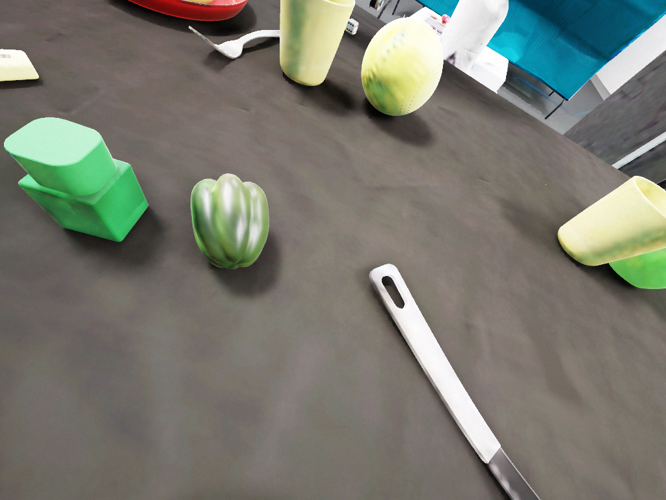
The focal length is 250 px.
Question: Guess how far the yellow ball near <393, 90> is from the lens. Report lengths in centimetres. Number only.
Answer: 27.2

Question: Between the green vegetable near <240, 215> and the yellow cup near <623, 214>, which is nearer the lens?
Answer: green vegetable

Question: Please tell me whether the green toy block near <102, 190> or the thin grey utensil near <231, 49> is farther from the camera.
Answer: thin grey utensil

